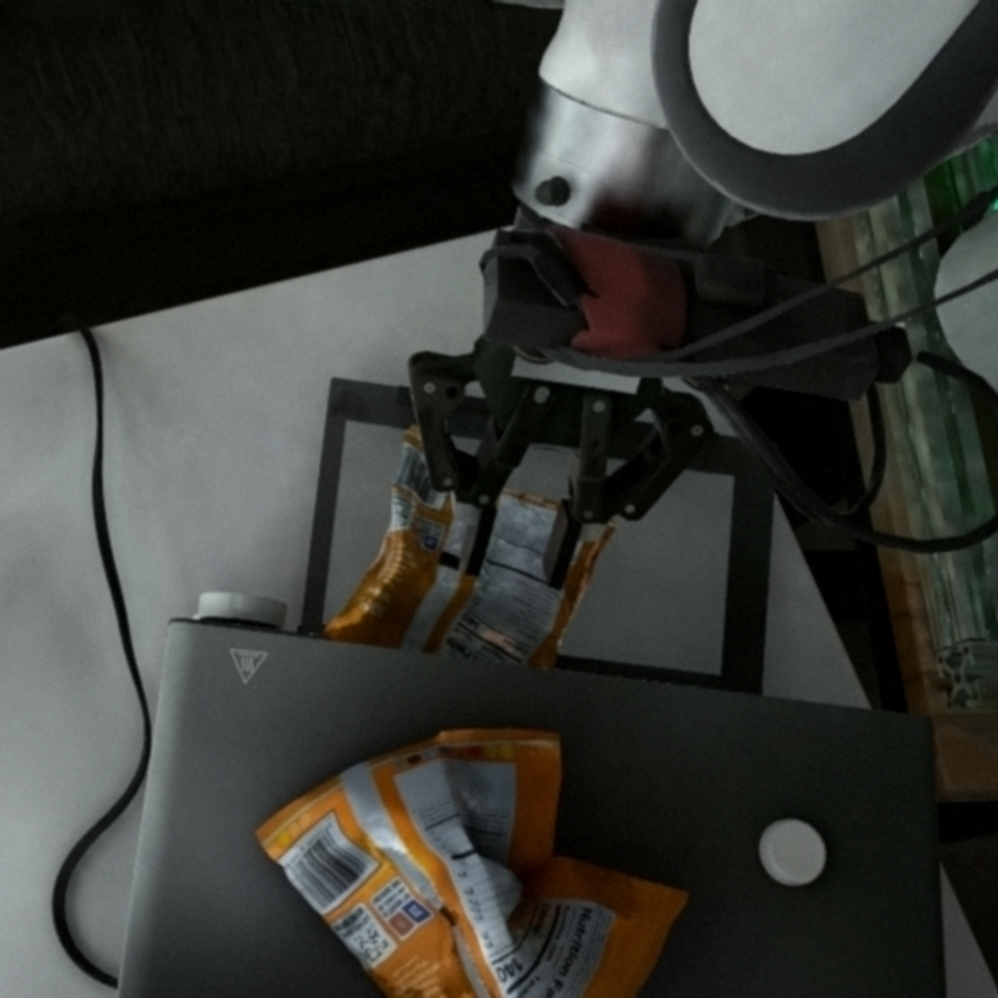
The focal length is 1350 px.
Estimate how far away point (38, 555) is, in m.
0.795
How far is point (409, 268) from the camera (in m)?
0.894
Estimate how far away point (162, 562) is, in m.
0.805
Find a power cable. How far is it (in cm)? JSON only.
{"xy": [102, 978], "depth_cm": 71.8}
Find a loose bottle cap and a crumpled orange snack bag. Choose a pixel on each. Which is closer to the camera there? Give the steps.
Loose bottle cap: pixel (789, 861), depth ≈ 58.4 cm
Crumpled orange snack bag: pixel (479, 858), depth ≈ 51.6 cm
Comparison: 51.6 < 58.4
Closer to the camera: crumpled orange snack bag
